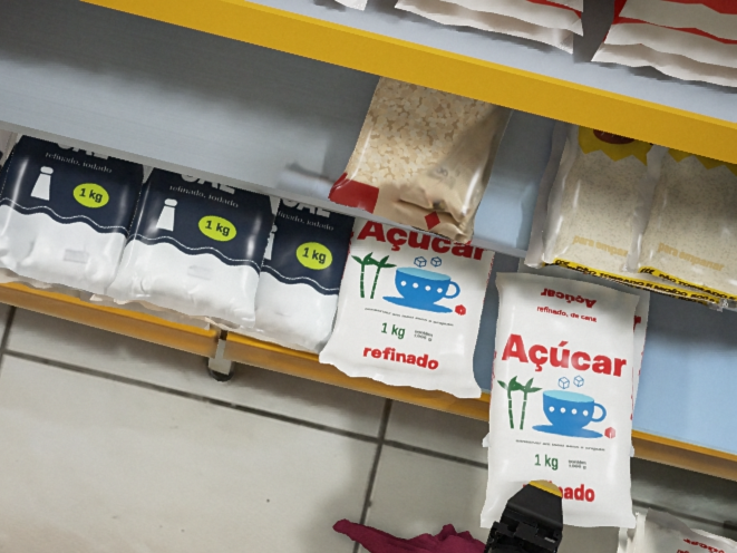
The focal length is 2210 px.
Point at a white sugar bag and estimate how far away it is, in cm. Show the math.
Location: (533, 404)
Endpoints: (490, 400), (633, 402)
Apparent size = sqrt((633 - 490)^2 + (402 - 400)^2) = 143 px
True size ≈ 14.6 cm
Distance = focal length * true size / apparent size = 2210 * 14.6 / 143 = 225.6 cm
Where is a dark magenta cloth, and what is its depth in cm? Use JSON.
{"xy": [449, 549], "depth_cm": 246.1}
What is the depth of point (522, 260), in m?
2.313
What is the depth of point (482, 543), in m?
2.470
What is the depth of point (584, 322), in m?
2.261
